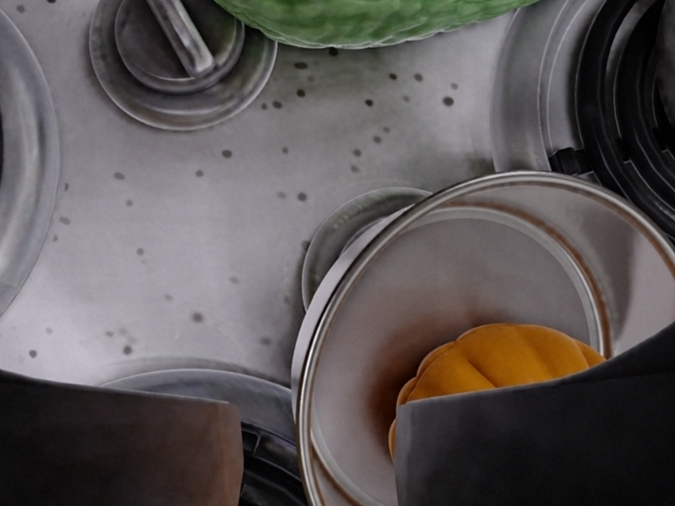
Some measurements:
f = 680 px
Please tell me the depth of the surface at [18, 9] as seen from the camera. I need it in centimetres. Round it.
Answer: ~19 centimetres
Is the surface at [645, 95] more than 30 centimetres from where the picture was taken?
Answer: no
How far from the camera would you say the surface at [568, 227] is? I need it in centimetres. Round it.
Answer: ~16 centimetres
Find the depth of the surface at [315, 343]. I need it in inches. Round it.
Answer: ~5 inches
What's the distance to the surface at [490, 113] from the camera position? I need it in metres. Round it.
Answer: ~0.19 metres
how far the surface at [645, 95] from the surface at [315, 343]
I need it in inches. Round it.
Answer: ~5 inches
